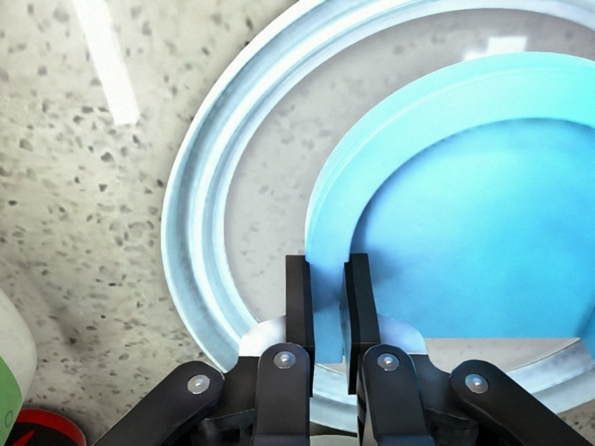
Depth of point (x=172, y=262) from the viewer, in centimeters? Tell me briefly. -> Measured from the camera, point (x=172, y=262) is 17.0 cm away.
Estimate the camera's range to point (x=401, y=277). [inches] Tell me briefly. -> Measured from the camera, point (x=401, y=277) is 6.8 in away.
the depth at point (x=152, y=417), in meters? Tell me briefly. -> Point (x=152, y=417) is at a depth of 0.108 m.
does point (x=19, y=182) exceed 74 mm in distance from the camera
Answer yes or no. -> Yes.
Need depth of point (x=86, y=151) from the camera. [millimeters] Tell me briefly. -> Point (x=86, y=151) appears at a camera distance of 163 mm.
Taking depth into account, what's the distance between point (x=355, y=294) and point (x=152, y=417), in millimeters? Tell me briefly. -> The direct distance between point (x=355, y=294) and point (x=152, y=417) works out to 61 mm.
